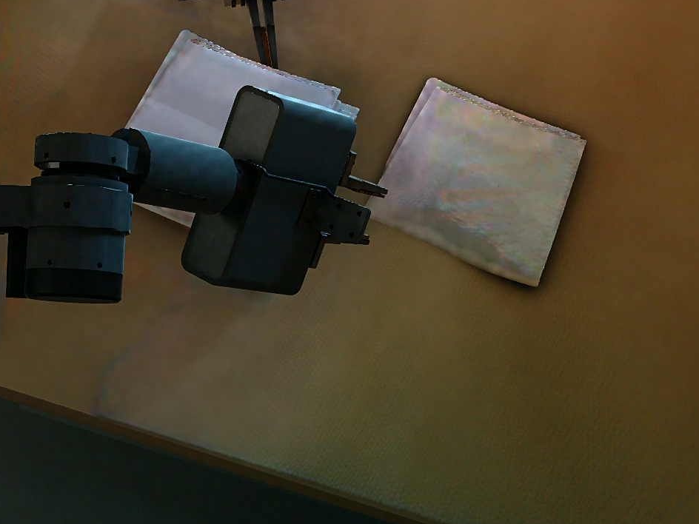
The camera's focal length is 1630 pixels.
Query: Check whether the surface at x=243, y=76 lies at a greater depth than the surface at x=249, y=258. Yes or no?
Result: Yes
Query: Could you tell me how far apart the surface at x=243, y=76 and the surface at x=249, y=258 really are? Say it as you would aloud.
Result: Twenty-four centimetres
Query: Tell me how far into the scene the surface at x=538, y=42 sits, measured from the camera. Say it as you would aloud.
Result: One hundred forty-four centimetres
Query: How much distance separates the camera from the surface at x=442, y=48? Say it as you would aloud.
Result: One hundred forty-three centimetres
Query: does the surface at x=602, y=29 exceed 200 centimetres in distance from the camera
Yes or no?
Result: No
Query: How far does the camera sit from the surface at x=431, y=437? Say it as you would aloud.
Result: One hundred twenty-seven centimetres
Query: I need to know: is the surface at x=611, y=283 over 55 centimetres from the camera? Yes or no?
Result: Yes
